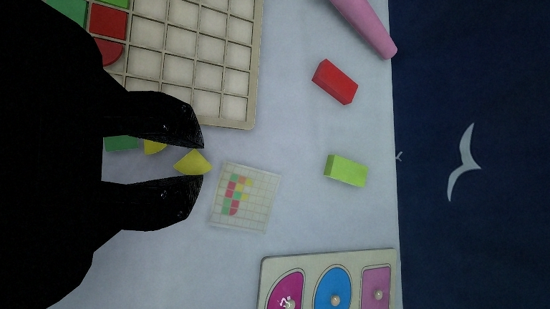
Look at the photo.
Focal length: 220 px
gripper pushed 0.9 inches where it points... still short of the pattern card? Yes
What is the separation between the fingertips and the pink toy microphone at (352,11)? 10.4 inches
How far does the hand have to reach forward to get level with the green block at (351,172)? 4.0 inches
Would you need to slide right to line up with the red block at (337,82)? Yes
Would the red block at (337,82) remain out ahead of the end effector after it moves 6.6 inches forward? No
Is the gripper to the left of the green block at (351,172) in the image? Yes
